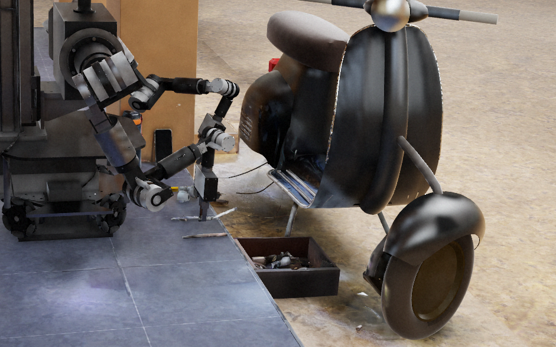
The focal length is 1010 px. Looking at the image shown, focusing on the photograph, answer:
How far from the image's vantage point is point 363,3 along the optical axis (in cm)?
330.4

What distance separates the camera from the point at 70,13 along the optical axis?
3234 millimetres

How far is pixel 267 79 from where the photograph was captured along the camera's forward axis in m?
4.09

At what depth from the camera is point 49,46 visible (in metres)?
3.48

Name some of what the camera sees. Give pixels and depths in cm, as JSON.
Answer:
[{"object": "grey metal carburetor", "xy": [184, 194], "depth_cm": 375.5}]

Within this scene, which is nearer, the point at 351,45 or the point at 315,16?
the point at 351,45

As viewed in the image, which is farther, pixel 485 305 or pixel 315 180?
pixel 315 180

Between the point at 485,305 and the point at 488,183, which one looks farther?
the point at 488,183

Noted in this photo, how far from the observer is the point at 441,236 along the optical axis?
9.925 feet

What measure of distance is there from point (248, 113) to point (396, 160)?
3.038 feet

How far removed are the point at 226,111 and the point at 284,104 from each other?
0.796ft

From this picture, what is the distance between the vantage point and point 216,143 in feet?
10.80

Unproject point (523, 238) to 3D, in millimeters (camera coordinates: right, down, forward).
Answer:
(1003, 267, 4145)

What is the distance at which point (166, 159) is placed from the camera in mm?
3229

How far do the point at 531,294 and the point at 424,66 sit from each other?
94.5 centimetres

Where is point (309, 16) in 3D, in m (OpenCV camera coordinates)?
(0.132, -0.648, 4.190)

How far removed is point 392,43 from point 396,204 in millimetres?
616

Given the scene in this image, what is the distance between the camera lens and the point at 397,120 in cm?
328.3
